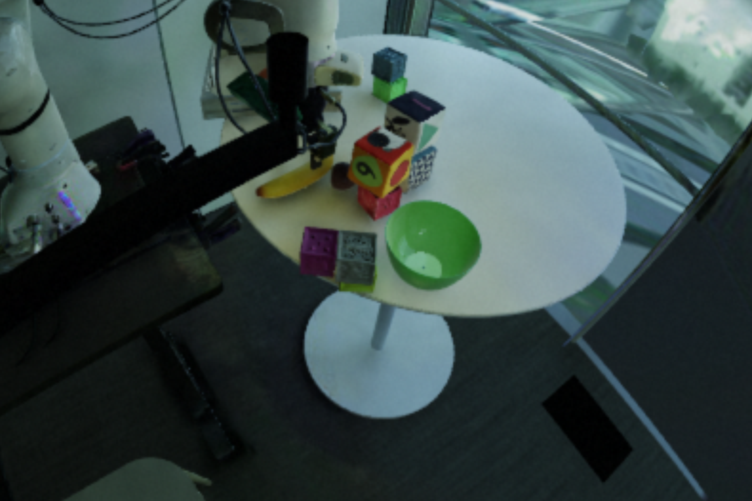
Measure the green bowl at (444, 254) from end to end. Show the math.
Real size: about 15.0 cm
Endpoints: (395, 209), (462, 275)
Size in the image = sqrt((462 - 395)^2 + (275 - 209)^2) = 94 px
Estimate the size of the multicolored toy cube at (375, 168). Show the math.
Real size: about 10.1 cm
Endpoints: (365, 188), (394, 135)
Size in the image = sqrt((394 - 365)^2 + (188 - 135)^2) = 60 px
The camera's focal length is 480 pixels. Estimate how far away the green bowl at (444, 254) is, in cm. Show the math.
Distance = focal length * real size / size in the image = 480 * 15.0 / 94 = 76.6 cm
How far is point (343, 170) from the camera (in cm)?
81.1
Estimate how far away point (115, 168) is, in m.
0.872
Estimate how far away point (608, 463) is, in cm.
171.8
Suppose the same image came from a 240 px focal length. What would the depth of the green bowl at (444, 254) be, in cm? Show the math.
Distance = focal length * real size / size in the image = 240 * 15.0 / 94 = 38.3 cm
